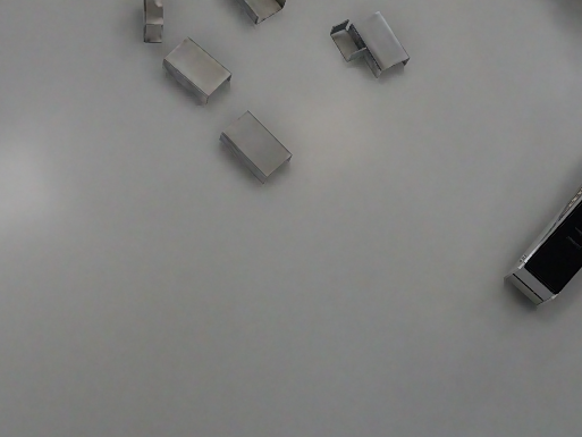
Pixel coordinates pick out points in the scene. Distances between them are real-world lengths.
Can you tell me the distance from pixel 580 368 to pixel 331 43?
0.136 m

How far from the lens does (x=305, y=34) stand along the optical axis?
1.090 ft

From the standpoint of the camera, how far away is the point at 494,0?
35.0 centimetres

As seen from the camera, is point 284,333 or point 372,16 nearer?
point 284,333

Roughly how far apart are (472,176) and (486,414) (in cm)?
7.9

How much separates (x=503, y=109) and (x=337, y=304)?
0.094 metres

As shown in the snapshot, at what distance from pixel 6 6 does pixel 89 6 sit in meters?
0.027

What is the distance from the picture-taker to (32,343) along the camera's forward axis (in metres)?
0.284

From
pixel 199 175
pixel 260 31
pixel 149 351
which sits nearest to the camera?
pixel 149 351

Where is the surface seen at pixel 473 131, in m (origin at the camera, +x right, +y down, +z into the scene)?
(0.063, -0.030, 0.332)

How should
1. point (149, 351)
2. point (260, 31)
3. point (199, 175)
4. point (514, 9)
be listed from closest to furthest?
point (149, 351) < point (199, 175) < point (260, 31) < point (514, 9)

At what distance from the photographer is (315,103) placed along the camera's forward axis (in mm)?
324

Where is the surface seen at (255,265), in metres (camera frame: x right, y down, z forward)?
(-0.011, 0.015, 0.303)

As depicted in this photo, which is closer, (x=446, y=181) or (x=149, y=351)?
(x=149, y=351)

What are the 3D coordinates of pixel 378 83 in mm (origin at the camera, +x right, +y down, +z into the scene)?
(30, -47, 331)

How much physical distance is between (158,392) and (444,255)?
4.00 inches

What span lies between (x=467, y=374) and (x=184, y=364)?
0.291 ft

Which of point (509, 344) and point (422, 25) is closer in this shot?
point (509, 344)

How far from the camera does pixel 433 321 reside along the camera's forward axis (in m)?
0.307

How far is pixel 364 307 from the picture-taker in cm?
30.5

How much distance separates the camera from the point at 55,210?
0.297 meters

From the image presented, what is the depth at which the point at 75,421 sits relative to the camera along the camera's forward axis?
27.9 cm

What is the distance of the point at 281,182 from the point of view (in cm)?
31.3
